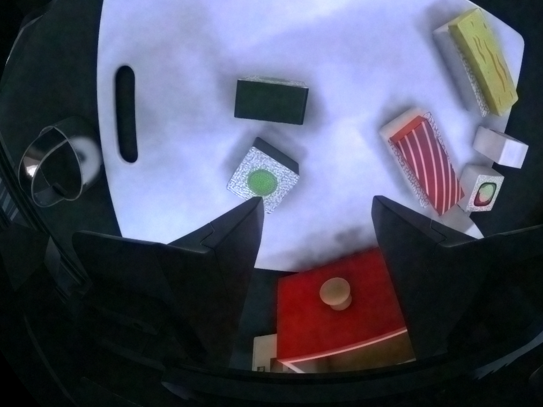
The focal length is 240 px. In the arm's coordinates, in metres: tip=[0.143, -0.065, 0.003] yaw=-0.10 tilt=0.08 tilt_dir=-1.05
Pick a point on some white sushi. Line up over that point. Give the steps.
White sushi: pixel (501, 152)
Where the gripper would land: (308, 153)
Offset right in the image ≈ 0.143 m
Offset up in the image ≈ 0.014 m
Image right, in the arm's axes = (cos(yaw), sin(yaw)) = (cos(-0.10), sin(-0.10)) = (0.995, -0.100)
Image up, in the arm's axes = (-sin(yaw), cos(yaw)) = (0.100, 0.995)
Move = offset right · image right + offset up · image up = 0.143 · (0.995, -0.100) + 0.014 · (0.100, 0.995) = (0.144, 0.000) m
Goal = tip + move = (0.143, -0.065) + (0.144, 0.000) = (0.287, -0.065) m
Distance to move = √(0.144² + 0.000²) = 0.144 m
Already lined up (within 0.02 m)? 0.144 ≥ 0.02, so no
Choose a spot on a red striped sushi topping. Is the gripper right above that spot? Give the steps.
Red striped sushi topping: pixel (437, 176)
Where the gripper would land: (308, 153)
Offset right in the image ≈ 0.086 m
Offset up in the image ≈ -0.005 m
Image right, in the arm's axes = (cos(yaw), sin(yaw)) = (cos(-0.10), sin(-0.10)) = (0.995, -0.100)
Image up, in the arm's axes = (-sin(yaw), cos(yaw)) = (0.100, 0.995)
Move = offset right · image right + offset up · image up = 0.086 · (0.995, -0.100) + (-0.005) · (0.100, 0.995) = (0.085, -0.014) m
Goal = tip + move = (0.143, -0.065) + (0.085, -0.014) = (0.228, -0.079) m
Distance to move = √(0.085² + (-0.014)²) = 0.086 m
Lined up (within 0.02 m)? 0.086 ≥ 0.02, so no
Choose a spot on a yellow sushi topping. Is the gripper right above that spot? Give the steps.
Yellow sushi topping: pixel (484, 59)
Where the gripper would land: (308, 153)
Offset right in the image ≈ 0.113 m
Offset up in the image ≈ 0.078 m
Image right, in the arm's axes = (cos(yaw), sin(yaw)) = (cos(-0.10), sin(-0.10)) = (0.995, -0.100)
Image up, in the arm's axes = (-sin(yaw), cos(yaw)) = (0.100, 0.995)
Move = offset right · image right + offset up · image up = 0.113 · (0.995, -0.100) + 0.078 · (0.100, 0.995) = (0.120, 0.066) m
Goal = tip + move = (0.143, -0.065) + (0.120, 0.066) = (0.263, 0.001) m
Distance to move = √(0.120² + 0.066²) = 0.137 m
Lined up (within 0.02 m)? 0.137 ≥ 0.02, so no
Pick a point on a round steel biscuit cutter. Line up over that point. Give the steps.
Round steel biscuit cutter: pixel (74, 133)
Where the gripper would land: (308, 153)
Offset right in the image ≈ -0.194 m
Offset up in the image ≈ 0.035 m
Image right, in the arm's axes = (cos(yaw), sin(yaw)) = (cos(-0.10), sin(-0.10)) = (0.995, -0.100)
Image up, in the arm's axes = (-sin(yaw), cos(yaw)) = (0.100, 0.995)
Move = offset right · image right + offset up · image up = -0.194 · (0.995, -0.100) + 0.035 · (0.100, 0.995) = (-0.190, 0.054) m
Goal = tip + move = (0.143, -0.065) + (-0.190, 0.054) = (-0.047, -0.011) m
Distance to move = √((-0.190)² + 0.054²) = 0.198 m
Already lined up (within 0.02 m)? 0.198 ≥ 0.02, so no
